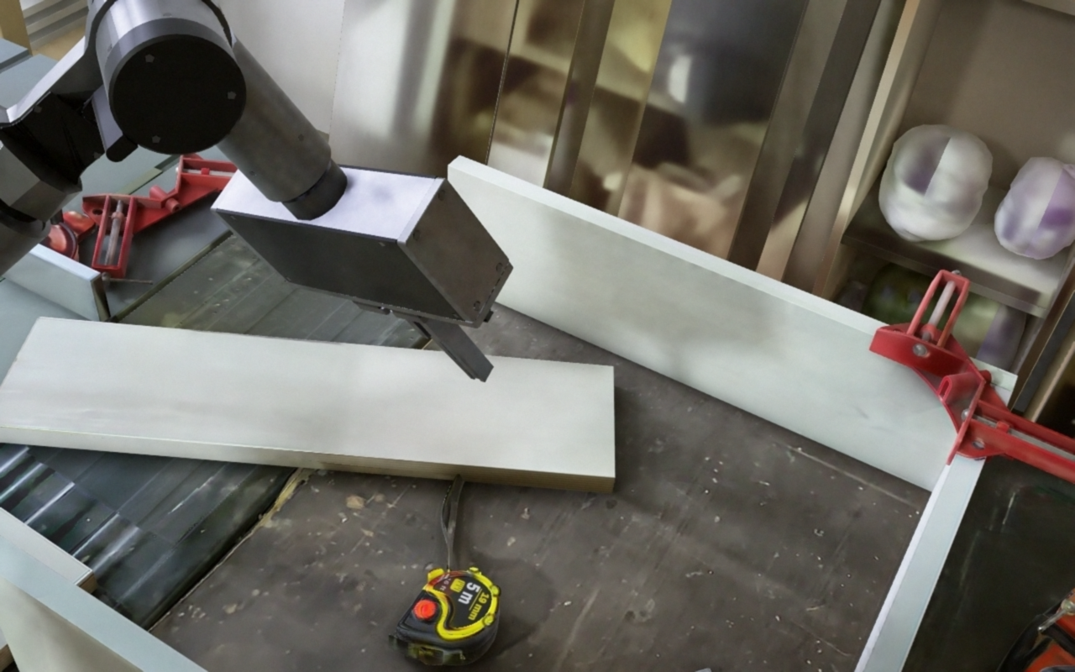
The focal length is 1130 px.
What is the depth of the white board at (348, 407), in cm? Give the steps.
Physical size ≈ 47.5 cm
Endpoints: (4, 378), (614, 430)
Size in pixels = √((614 − 4)² + (430 − 378)²) = 612 px
Distance = focal length × physical size ÷ size in pixels = 1130 × 47.5 ÷ 612 = 87.7 cm
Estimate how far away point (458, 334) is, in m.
0.709
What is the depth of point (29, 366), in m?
0.889
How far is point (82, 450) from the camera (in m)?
0.857
